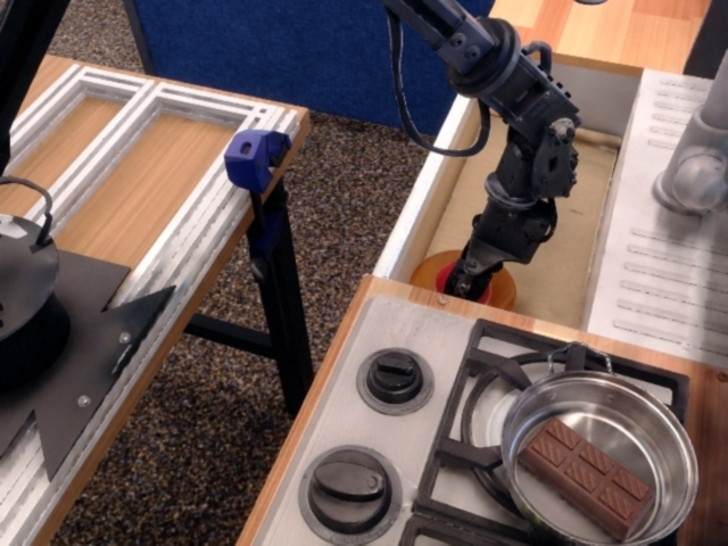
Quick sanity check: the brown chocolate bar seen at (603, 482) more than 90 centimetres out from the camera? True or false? False.
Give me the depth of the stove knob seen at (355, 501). 39 centimetres.
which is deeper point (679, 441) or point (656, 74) Point (656, 74).
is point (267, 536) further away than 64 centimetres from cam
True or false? False.
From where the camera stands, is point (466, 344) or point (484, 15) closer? Point (466, 344).
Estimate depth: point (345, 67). 135 centimetres.
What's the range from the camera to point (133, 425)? 105 centimetres.
